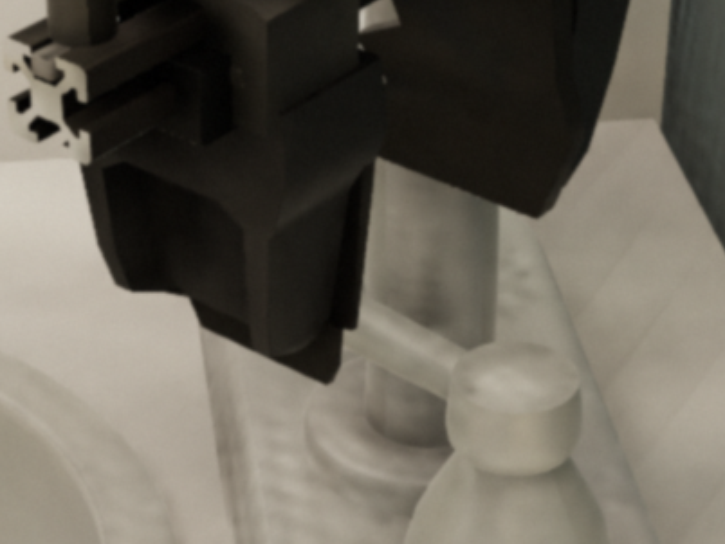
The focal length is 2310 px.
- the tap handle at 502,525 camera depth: 28 centimetres
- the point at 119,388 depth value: 38 centimetres
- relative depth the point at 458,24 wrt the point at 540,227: -16 centimetres
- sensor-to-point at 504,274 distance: 38 centimetres
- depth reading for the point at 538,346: 29 centimetres
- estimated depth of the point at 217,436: 37 centimetres
